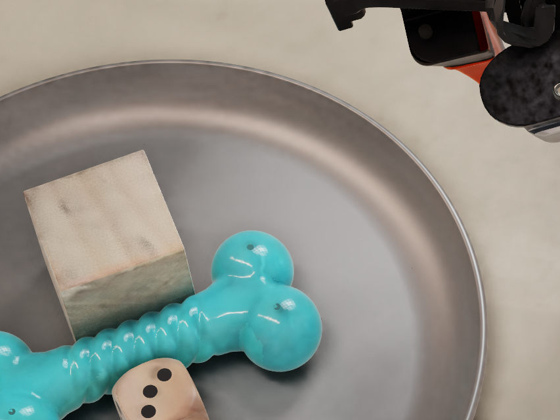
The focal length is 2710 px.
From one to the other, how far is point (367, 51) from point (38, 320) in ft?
0.576

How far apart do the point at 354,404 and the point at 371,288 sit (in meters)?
0.051

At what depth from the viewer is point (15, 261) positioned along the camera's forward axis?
1.047 metres

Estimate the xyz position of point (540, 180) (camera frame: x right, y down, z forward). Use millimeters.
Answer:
(100, -12, 1046)

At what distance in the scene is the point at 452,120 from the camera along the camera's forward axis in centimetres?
106.6

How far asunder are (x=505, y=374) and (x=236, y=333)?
10.0 centimetres

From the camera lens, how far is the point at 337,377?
1002 mm

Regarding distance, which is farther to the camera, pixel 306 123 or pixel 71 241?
pixel 306 123

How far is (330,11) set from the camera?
0.897 meters

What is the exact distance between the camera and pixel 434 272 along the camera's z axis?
3.348 ft

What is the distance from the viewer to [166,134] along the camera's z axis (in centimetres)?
107.4

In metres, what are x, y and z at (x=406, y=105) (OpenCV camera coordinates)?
(0.050, -0.041, 1.073)

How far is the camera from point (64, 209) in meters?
0.997

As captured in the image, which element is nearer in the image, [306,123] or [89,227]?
[89,227]

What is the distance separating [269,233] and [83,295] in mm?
92

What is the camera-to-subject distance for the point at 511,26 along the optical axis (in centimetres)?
81.7

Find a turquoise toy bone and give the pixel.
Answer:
[264, 270]

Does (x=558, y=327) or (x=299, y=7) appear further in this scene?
(x=299, y=7)
